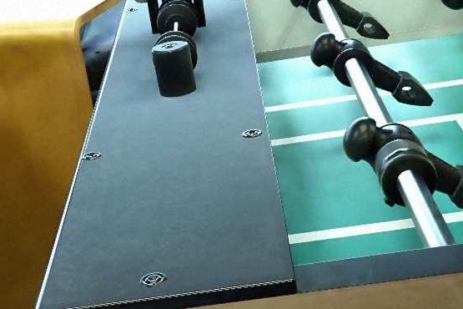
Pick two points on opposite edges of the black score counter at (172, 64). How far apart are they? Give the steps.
True span ≈ 3.9 cm
Endpoints: (168, 41), (179, 95)
Span in the image = √((179 - 168)² + (95 - 41)²) = 55 px
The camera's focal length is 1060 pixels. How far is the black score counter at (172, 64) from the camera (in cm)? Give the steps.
Depth = focal length · true span / span in the image = 1060 · 3.9 / 55 = 75.2 cm
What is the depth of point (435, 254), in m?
0.47
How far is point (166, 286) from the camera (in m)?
0.46
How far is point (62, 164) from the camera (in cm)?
206.1
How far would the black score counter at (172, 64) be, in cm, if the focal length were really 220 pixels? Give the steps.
Depth = focal length · true span / span in the image = 220 · 3.9 / 55 = 15.6 cm
